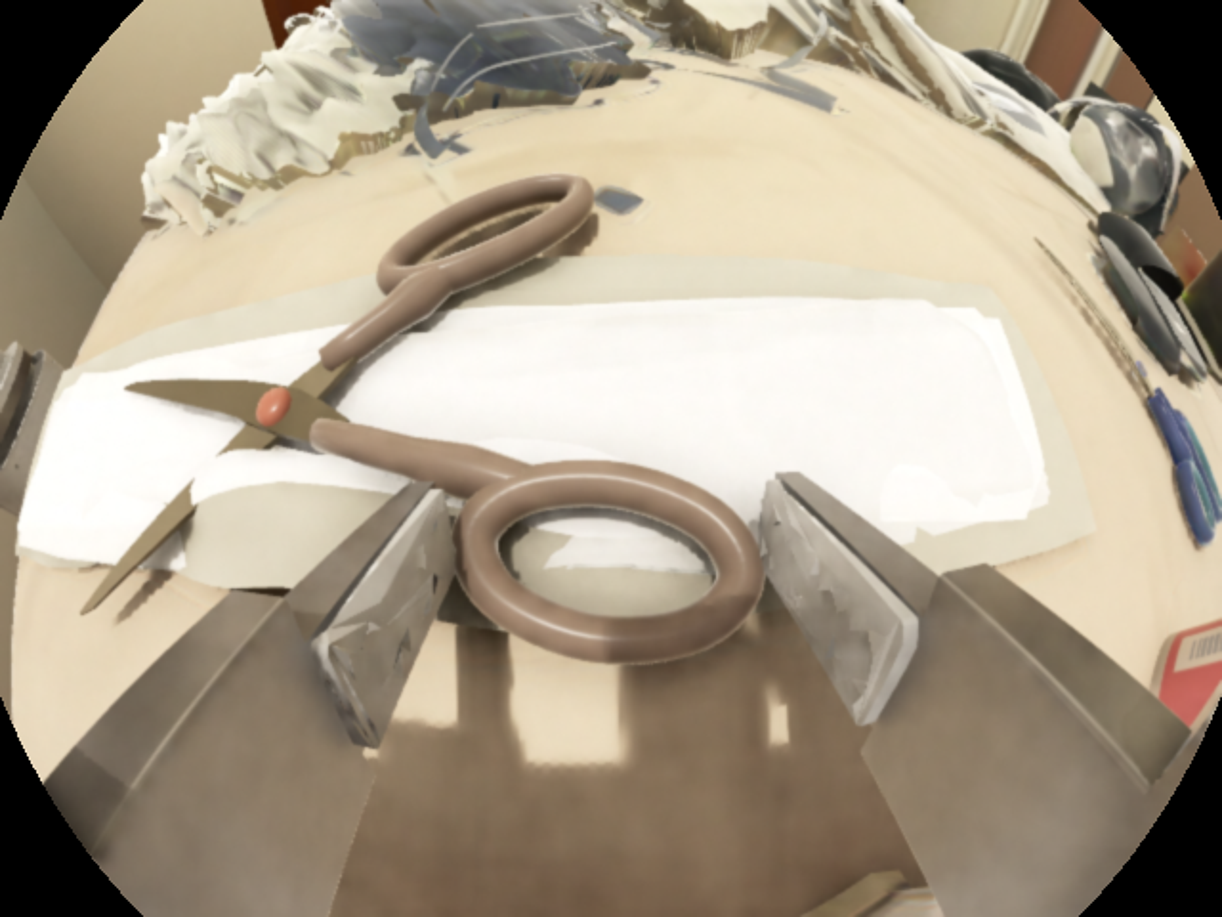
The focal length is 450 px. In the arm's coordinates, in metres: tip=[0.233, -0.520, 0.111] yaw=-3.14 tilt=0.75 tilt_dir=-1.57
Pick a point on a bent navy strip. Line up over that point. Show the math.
Bent navy strip: at (800, 88)
Spot straight below the gripper: (605, 548)
Error right in the picture ≈ 0.138 m
Error up in the picture ≈ 0.291 m
Picture right, in the arm's axes = (cos(yaw), sin(yaw)) = (cos(-3.14), sin(-3.14)) = (-1.000, -0.002)
Picture up, in the arm's axes = (-sin(yaw), cos(yaw)) = (0.002, -1.000)
Move = error right × picture right + error up × picture up = 0.138 × (-1.000, -0.002) + 0.291 × (0.002, -1.000) = (-0.137, -0.291) m
Target = tip + move = (0.233, -0.520) + (-0.137, -0.291) = (0.096, -0.811) m
Length of the move = √((-0.137)² + (-0.291)²) = 0.322 m
Lined up already (within 0.02 m)? 0.322 ≥ 0.02, so no
